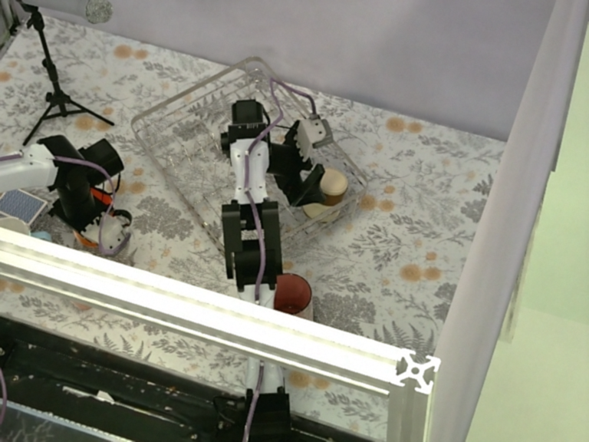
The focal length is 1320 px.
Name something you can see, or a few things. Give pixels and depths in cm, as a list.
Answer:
- metal wire dish rack (208, 80): 264.4 cm
- black microphone stand (58, 99): 268.1 cm

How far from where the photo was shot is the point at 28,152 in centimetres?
220.8

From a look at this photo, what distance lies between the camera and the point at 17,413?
236.3cm

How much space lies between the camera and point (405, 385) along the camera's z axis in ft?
4.23

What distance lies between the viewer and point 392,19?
251.7 centimetres

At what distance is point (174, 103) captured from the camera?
2755 mm

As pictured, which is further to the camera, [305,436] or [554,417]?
[554,417]

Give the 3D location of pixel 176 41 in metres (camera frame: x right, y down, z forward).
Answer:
(-0.252, -0.380, 2.812)

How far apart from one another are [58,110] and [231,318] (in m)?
1.52

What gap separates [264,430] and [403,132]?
0.76 m

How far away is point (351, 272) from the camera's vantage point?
2511 millimetres

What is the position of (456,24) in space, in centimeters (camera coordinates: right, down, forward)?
(30.2, -36.6, 246.5)

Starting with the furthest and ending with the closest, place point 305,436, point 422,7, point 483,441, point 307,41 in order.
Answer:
point 483,441
point 307,41
point 422,7
point 305,436

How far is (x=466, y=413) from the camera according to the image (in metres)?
2.18

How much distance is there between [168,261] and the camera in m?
2.54

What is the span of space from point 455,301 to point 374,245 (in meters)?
1.14

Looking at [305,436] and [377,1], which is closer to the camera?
[305,436]

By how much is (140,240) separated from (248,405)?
512mm
